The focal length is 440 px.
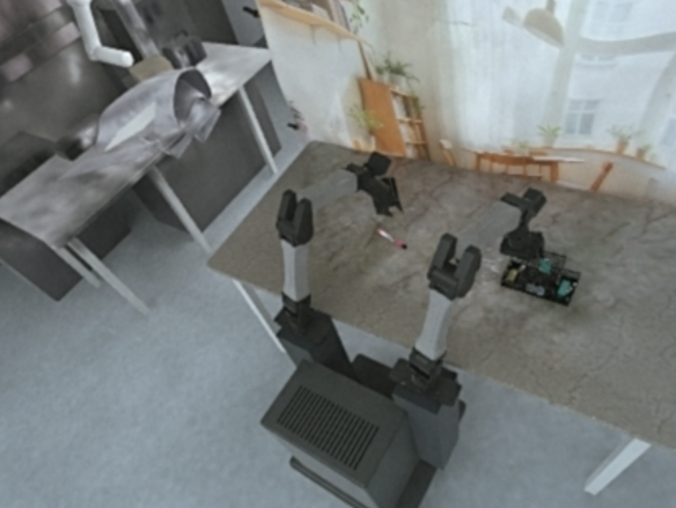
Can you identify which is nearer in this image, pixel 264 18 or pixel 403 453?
pixel 403 453

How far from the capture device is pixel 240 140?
3072mm

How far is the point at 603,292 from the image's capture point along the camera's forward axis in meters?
1.30

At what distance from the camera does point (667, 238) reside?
1368 mm

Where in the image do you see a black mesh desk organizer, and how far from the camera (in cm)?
(551, 279), 131.9 cm

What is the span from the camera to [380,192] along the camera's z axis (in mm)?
1389

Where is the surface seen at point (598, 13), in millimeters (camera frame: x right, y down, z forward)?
(602, -547, 1078)

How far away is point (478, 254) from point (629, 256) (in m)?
0.73

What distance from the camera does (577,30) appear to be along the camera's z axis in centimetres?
113.7

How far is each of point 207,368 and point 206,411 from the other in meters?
0.24

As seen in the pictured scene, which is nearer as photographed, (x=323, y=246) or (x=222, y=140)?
(x=323, y=246)

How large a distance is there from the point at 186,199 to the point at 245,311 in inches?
33.58

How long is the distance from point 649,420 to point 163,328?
7.667 feet

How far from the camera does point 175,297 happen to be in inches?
106.10

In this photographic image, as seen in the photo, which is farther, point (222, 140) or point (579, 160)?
point (222, 140)

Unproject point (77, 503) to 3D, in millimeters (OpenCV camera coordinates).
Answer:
(-1220, 1177, 1972)

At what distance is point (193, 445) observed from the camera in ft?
6.69

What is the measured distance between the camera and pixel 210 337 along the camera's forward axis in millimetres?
2433
